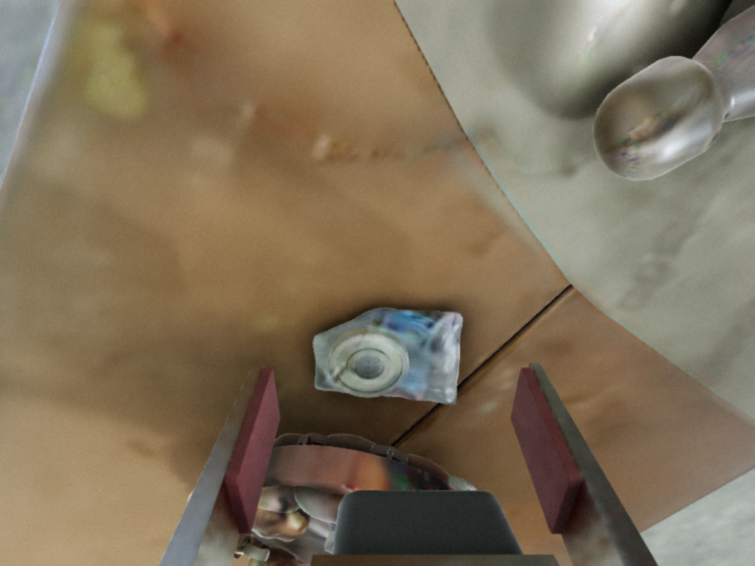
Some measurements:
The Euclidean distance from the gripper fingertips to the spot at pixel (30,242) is 144 millimetres.
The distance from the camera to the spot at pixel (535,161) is 146 millimetres.
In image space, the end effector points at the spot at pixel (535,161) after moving up.
